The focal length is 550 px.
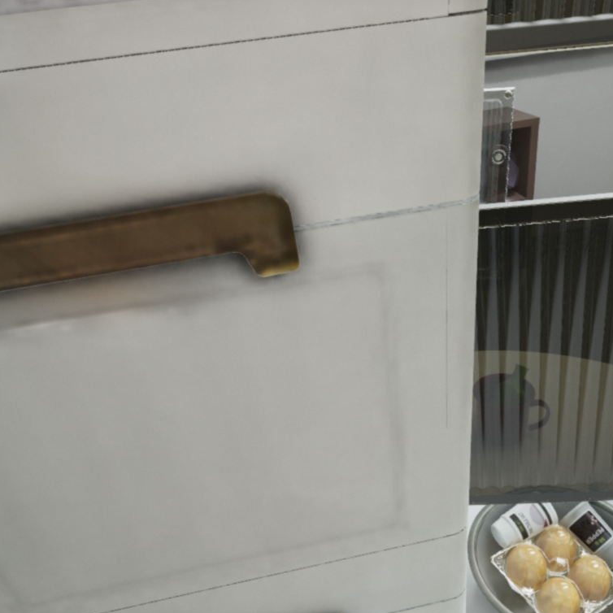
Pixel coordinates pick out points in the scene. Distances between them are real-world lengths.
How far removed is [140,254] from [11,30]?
0.07 m

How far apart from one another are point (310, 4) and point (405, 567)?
0.29 m

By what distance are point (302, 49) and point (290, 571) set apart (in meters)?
0.27

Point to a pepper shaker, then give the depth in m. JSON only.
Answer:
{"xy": [595, 530], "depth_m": 0.568}

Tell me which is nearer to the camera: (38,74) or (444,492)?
(38,74)

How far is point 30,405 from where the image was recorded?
0.24 meters

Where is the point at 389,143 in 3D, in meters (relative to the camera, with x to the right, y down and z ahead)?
(0.030, -0.059, 0.201)

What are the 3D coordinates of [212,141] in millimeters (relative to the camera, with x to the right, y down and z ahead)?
(-32, -56, 195)

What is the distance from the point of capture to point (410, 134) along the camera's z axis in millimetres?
201

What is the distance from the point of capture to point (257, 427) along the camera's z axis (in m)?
0.26

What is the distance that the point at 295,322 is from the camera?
23.4cm

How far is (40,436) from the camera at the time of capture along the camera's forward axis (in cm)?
24.5

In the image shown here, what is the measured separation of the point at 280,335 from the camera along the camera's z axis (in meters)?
0.24

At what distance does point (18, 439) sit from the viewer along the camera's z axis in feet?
0.80

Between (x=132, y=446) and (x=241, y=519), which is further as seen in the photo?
(x=241, y=519)

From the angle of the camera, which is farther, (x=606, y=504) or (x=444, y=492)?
(x=606, y=504)

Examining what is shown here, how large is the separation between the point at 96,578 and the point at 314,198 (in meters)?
0.23

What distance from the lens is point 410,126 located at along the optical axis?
0.655 ft
